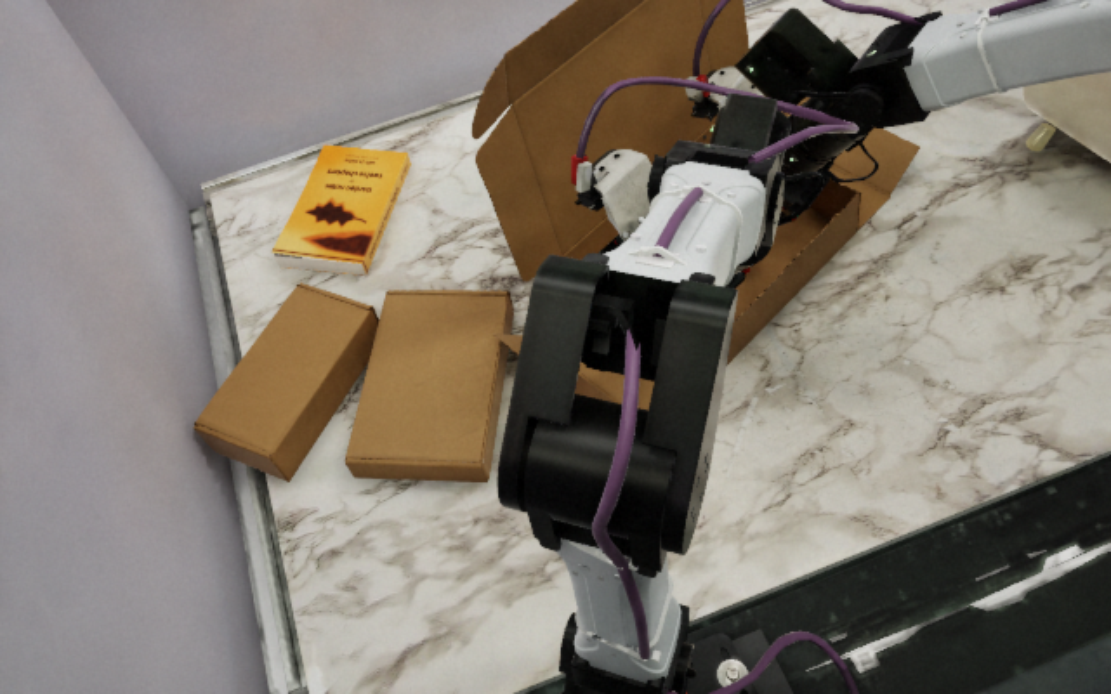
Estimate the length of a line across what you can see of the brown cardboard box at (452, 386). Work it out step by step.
True size ≈ 13.6 cm
Edges: (366, 374), (501, 394)
Size in the image = √((501 - 366)² + (394 - 374)²) = 136 px
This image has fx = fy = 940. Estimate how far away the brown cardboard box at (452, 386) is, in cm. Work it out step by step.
Distance from the camera = focal length × true size / size in the image = 940 × 13.6 / 136 = 94.0 cm
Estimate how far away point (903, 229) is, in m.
0.995
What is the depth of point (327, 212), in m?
1.080
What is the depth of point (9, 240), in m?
0.672
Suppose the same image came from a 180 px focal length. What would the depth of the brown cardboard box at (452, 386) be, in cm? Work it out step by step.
Distance from the camera = focal length × true size / size in the image = 180 × 13.6 / 136 = 18.0 cm
